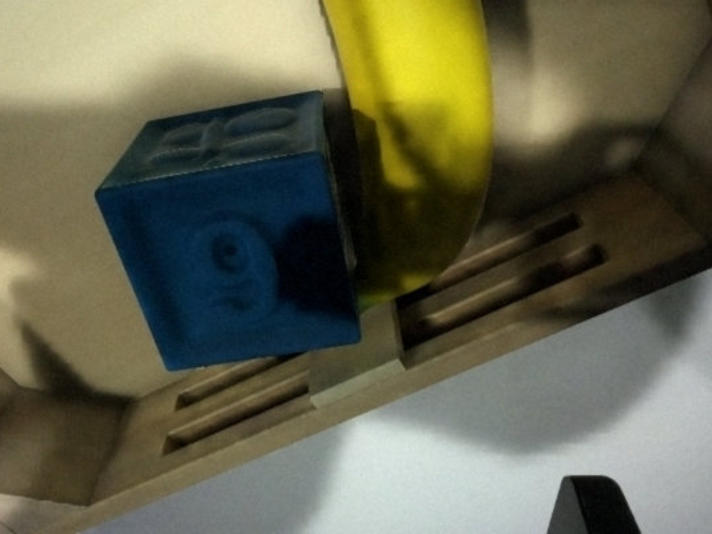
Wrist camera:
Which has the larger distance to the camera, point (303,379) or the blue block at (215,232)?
point (303,379)

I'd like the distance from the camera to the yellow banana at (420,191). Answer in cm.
16.6 centimeters

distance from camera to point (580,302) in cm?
17.3 centimeters

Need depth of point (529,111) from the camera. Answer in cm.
19.5 centimeters

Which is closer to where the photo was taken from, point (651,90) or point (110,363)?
point (651,90)

